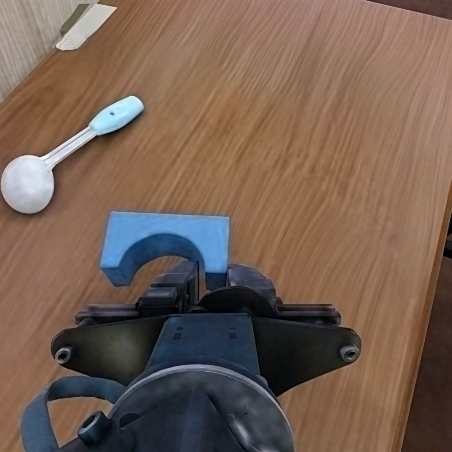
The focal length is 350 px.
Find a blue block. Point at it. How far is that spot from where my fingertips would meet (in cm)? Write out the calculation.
Where the fingertips would meet: pixel (213, 284), depth ~ 17.9 cm
Blue block: pixel (126, 235), depth ~ 17.5 cm
Forward = object depth - fingertip depth = 17.5 - 17.9 = -0.4 cm
Right of the fingertips ~ -4.3 cm
Down from the fingertips ~ -2.5 cm
Total distance = sqrt(forward**2 + right**2 + down**2) = sqrt((-0.4)**2 + (-4.3)**2 + (-2.5)**2) = 5.0 cm
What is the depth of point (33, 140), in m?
0.276
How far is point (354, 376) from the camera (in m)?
0.201
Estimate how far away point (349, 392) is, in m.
0.197
